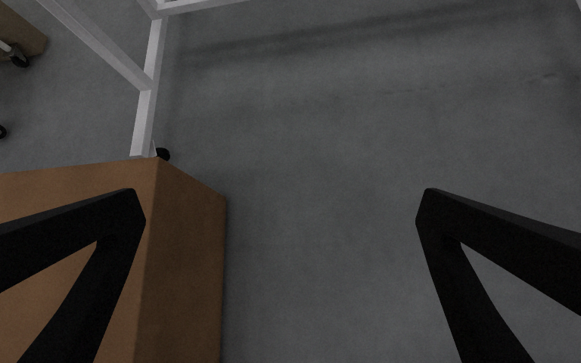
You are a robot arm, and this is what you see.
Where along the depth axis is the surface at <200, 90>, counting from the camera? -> The camera is 737mm from the surface at <200, 90>.
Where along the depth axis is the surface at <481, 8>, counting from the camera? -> The camera is 659mm from the surface at <481, 8>.
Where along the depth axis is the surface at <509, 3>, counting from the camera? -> The camera is 650mm from the surface at <509, 3>.
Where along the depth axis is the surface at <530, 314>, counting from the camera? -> The camera is 467mm from the surface at <530, 314>.
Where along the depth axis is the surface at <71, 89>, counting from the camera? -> The camera is 826mm from the surface at <71, 89>.
